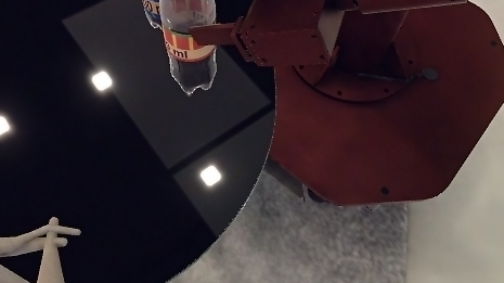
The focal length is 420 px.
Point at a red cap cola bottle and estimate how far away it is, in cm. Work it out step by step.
Pixel: (182, 7)
Edge pixels: (162, 28), (215, 18)
Apparent size = √((215 − 162)² + (28 − 18)²) = 54 px
Real size ≈ 6.1 cm
Depth = focal length × real size / apparent size = 420 × 6.1 / 54 = 47.4 cm
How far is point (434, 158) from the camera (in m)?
0.716
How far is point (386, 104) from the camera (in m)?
0.766
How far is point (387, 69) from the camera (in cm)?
78.9
